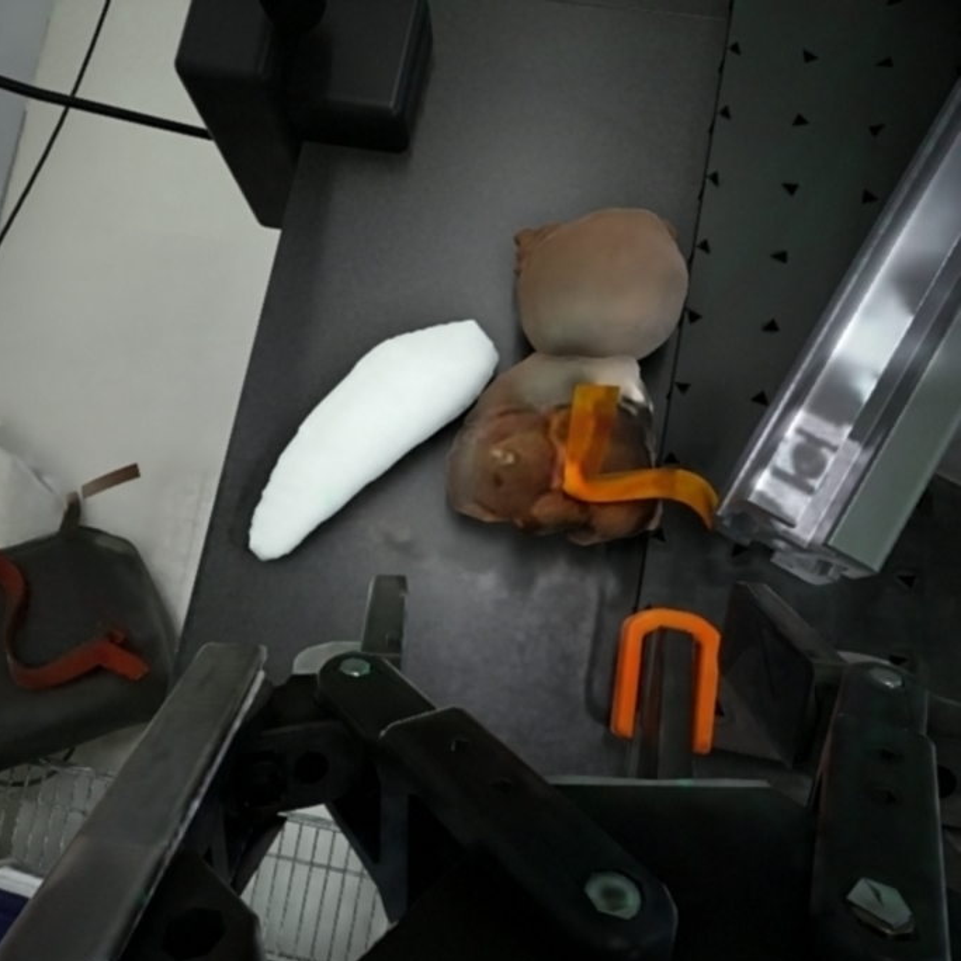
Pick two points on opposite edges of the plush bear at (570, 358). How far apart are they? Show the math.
True size: about 10.0 cm
Endpoints: (560, 222), (585, 545)
Size in the image = sqrt((585 - 560)^2 + (545 - 222)^2) = 324 px
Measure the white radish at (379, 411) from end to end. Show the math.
True size: about 9.9 cm
Endpoints: (254, 512), (481, 329)
Size in the image = sqrt((481 - 254)^2 + (512 - 329)^2) = 292 px
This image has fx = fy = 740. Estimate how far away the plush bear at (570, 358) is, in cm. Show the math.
Distance = focal length * true size / size in the image = 740 * 10.0 / 324 = 22.8 cm
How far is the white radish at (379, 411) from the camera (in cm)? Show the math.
Distance = focal length * true size / size in the image = 740 * 9.9 / 292 = 25.1 cm
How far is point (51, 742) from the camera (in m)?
0.830
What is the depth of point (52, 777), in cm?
103.0
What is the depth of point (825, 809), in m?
0.085
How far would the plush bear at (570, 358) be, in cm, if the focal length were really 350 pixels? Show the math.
Distance = focal length * true size / size in the image = 350 * 10.0 / 324 = 10.8 cm
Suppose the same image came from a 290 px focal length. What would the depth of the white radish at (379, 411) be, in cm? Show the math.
Distance = focal length * true size / size in the image = 290 * 9.9 / 292 = 9.8 cm
